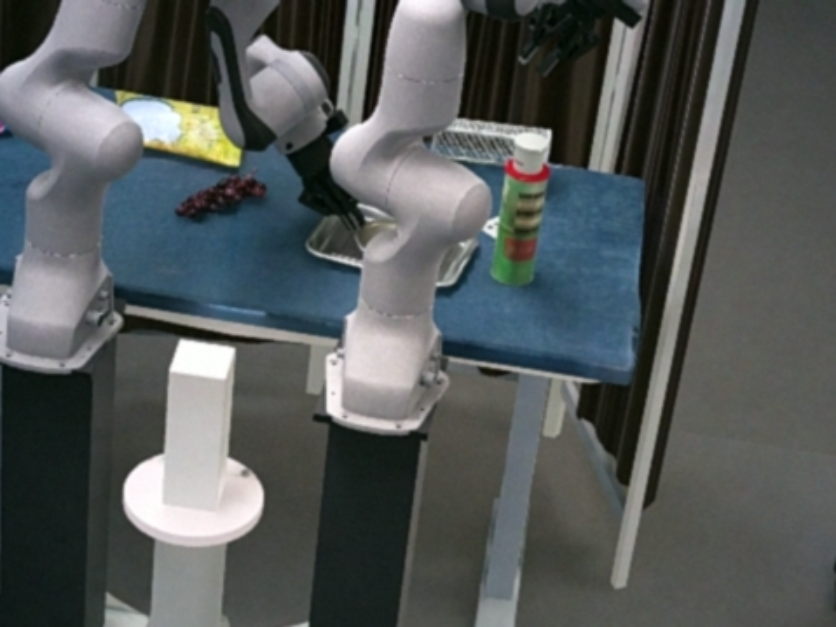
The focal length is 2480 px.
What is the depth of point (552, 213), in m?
4.186
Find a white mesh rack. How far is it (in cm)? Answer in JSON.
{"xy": [507, 138], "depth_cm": 422.3}
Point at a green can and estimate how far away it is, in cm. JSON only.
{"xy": [517, 224], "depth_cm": 391.9}
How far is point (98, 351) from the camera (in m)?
3.665
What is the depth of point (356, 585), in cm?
388.6
